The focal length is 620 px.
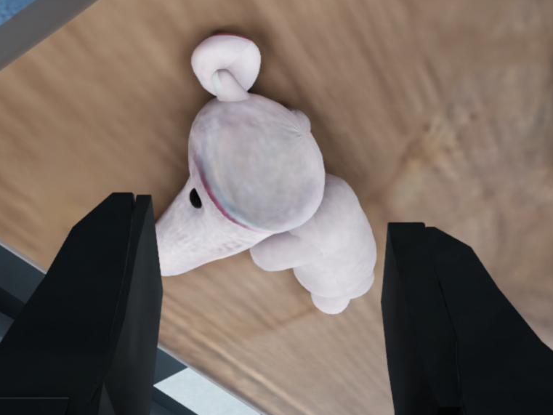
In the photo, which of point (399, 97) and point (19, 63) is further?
point (399, 97)

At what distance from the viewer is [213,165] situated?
0.12 m

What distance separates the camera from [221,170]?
117mm

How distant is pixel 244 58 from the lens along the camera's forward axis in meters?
0.12

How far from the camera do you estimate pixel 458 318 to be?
8.6cm

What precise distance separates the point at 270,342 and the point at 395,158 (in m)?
0.08

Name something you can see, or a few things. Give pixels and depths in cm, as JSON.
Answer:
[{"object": "pink plush toy", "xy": [272, 204], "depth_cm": 12.1}]

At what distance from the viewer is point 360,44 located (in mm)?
134

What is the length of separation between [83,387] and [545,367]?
0.06 meters

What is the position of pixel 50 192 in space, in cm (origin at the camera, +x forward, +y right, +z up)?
(14.4, -5.3, 0.4)

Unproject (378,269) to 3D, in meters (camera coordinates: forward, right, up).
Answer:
(0.191, 0.032, -0.019)

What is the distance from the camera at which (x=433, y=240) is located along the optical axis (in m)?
0.10

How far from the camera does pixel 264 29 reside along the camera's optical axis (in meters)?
0.13

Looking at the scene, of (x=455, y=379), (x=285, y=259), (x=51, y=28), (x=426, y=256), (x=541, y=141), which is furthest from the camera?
(x=541, y=141)

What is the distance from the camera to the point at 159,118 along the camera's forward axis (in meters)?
0.14

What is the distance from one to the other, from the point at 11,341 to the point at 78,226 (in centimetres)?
2.2

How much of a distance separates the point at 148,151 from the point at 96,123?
0.01 m

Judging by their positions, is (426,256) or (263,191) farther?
(263,191)
